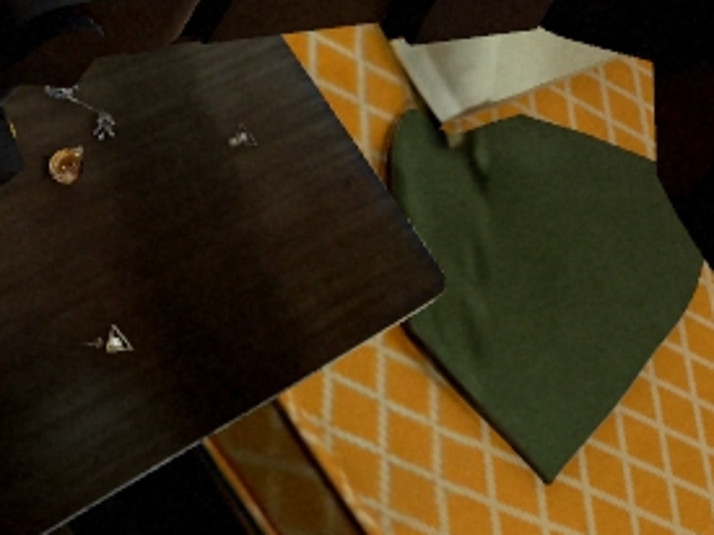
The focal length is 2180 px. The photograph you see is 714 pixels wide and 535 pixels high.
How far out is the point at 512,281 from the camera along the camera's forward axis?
2.054 meters

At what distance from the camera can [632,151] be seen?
2.358m

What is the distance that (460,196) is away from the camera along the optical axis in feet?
6.809

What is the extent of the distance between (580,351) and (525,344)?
0.080 metres

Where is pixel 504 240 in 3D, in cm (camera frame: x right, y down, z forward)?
(14.0, -2.6, 208.5)

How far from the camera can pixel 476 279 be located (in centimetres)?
201.2

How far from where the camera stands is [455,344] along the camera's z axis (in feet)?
6.410

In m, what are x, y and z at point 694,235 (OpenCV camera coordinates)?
(0.161, -0.015, 1.058)

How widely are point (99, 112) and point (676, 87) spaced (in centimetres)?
39.8

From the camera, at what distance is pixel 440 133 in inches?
83.87

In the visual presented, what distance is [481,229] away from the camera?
206.5cm

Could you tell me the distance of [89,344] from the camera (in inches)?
48.82

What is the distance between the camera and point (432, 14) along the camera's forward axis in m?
1.072

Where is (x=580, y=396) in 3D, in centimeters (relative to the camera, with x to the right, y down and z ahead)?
(20.6, 11.9, 203.7)
